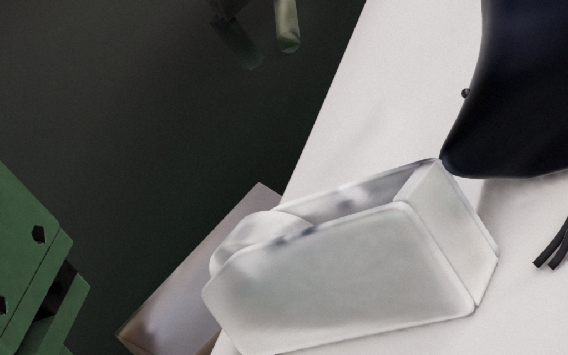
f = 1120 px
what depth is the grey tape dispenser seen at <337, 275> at 35.0 inches.
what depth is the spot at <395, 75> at 48.1 inches.
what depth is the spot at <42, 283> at 11.5 inches.
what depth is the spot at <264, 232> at 36.5 inches.
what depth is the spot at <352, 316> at 35.6 inches.
